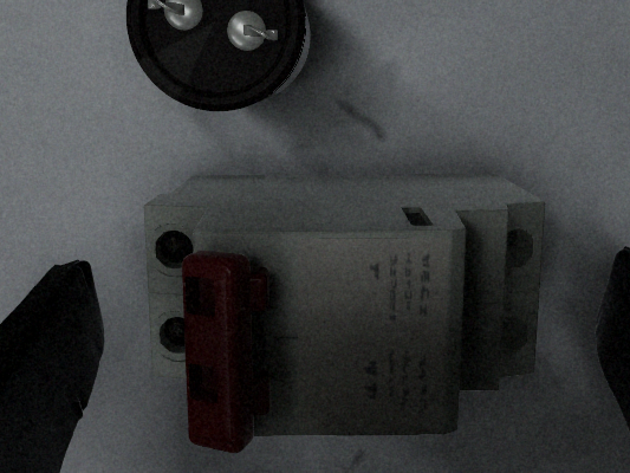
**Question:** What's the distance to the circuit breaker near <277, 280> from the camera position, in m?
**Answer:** About 0.111 m.

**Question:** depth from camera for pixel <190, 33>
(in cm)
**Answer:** About 11.8 cm.

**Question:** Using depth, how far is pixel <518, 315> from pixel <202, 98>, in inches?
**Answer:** About 2.7 in.

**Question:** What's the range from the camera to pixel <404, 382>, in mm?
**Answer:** About 114 mm.

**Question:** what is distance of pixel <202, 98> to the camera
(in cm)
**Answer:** About 11.9 cm.

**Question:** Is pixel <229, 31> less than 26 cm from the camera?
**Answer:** Yes.

